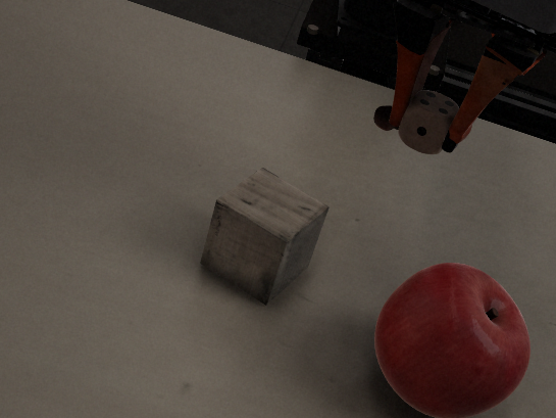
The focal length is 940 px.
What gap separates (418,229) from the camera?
63.2cm

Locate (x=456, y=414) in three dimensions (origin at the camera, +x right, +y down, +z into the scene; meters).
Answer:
(0.090, 0.104, 0.468)

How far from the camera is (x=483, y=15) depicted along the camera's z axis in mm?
497

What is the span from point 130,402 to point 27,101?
0.259 metres

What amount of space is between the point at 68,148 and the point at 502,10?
306 mm

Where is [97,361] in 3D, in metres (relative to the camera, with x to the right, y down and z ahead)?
(-0.091, 0.077, 0.475)

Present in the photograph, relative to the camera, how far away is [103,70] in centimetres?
69.0

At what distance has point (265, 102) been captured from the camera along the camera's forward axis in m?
0.710

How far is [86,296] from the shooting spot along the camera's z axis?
1.668ft

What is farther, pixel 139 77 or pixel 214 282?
pixel 139 77

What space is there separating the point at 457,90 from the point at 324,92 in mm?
177

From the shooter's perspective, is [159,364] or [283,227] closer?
[159,364]

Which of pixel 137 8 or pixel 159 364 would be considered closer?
pixel 159 364

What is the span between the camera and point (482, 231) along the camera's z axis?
648mm

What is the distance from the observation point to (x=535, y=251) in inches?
25.37

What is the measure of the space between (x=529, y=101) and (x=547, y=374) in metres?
0.392

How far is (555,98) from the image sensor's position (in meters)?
0.887
